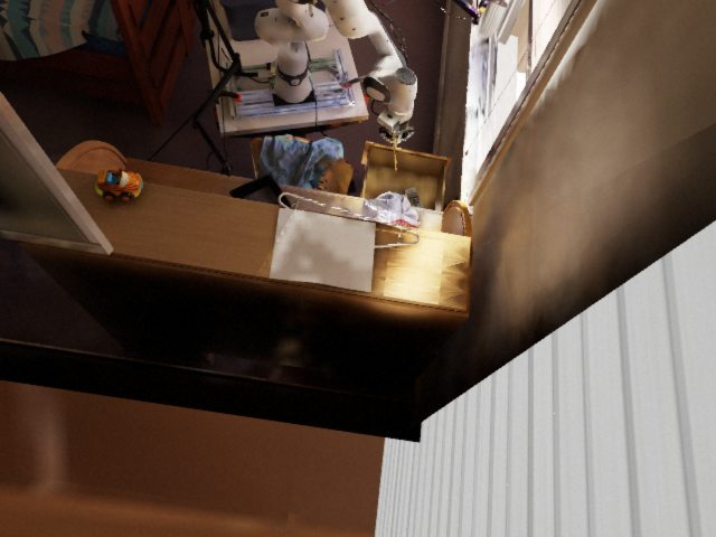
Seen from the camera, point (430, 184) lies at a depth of 2.4 m.
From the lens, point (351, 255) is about 1.6 m away.
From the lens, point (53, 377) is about 2.5 m away.
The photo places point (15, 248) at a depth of 2.7 m.
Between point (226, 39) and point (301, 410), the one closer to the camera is point (226, 39).
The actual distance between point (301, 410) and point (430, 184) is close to 1.2 m.
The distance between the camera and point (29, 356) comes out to 2.5 m.
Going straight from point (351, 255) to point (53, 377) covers 1.7 m.
